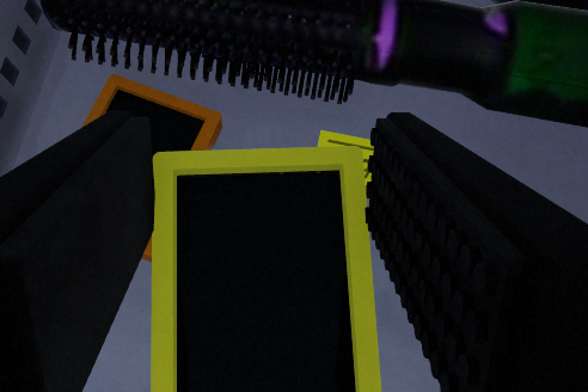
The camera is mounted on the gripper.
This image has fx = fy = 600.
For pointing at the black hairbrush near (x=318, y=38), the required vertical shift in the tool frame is up.
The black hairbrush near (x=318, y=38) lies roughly 3.6 in from the fingertips.
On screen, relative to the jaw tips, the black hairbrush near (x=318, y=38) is higher.
